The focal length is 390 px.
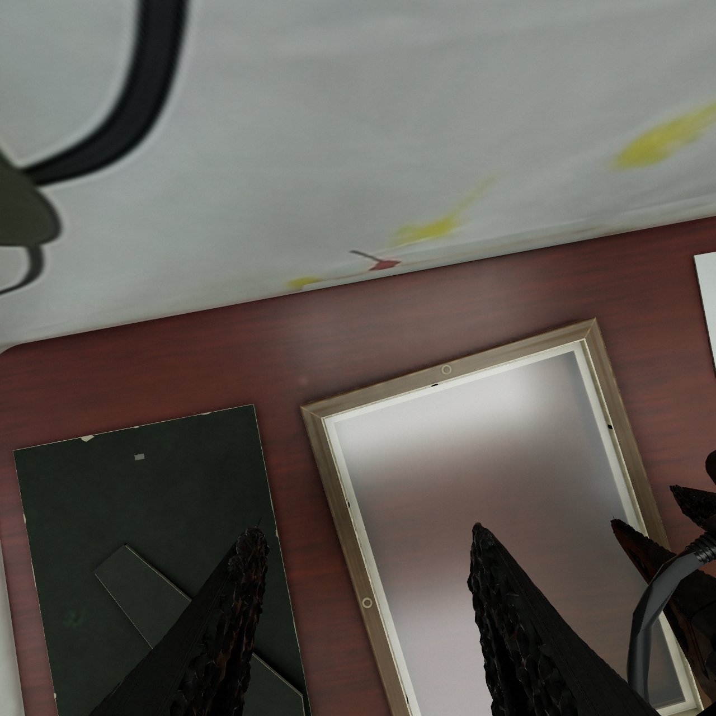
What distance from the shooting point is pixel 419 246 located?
0.856 ft

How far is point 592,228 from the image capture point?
0.294m

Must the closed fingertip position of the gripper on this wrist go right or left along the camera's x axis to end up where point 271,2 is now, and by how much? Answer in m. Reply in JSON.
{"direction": "left", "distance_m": 0.021}

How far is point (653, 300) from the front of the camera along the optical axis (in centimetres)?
31.5

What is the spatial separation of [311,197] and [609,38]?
0.365 feet

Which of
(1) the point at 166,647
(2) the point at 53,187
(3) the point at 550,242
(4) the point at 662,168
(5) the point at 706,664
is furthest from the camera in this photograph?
(3) the point at 550,242

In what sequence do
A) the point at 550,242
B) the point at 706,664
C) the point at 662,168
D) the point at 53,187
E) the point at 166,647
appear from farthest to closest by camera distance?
the point at 550,242 > the point at 662,168 > the point at 706,664 > the point at 53,187 > the point at 166,647

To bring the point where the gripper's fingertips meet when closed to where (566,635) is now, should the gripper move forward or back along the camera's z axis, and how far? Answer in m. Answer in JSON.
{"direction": "back", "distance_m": 0.037}

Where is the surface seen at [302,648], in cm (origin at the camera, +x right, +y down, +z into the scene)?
(-4.4, 23.3, 31.6)

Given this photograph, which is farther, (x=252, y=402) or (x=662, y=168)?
(x=252, y=402)

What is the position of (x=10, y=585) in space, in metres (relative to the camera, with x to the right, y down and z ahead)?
(-0.285, 0.187, 0.323)

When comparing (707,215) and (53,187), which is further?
(707,215)

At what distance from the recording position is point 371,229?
216mm

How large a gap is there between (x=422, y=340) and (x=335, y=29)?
24.0cm

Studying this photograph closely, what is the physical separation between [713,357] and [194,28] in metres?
0.395

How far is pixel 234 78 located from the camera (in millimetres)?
103

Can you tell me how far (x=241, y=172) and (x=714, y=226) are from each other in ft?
1.221

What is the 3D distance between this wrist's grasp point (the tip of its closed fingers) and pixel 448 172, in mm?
150

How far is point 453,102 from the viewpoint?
129 millimetres

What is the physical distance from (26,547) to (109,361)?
0.167 metres

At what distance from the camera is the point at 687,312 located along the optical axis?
0.314 metres

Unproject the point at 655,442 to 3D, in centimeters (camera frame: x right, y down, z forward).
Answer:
(23.6, 6.7, 31.2)

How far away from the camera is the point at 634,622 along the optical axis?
0.457 feet

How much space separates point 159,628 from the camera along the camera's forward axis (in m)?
0.310

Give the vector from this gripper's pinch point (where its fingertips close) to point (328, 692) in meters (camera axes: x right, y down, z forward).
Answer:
(-0.026, 0.217, 0.206)

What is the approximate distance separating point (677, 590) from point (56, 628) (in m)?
0.426

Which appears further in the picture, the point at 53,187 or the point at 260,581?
the point at 53,187
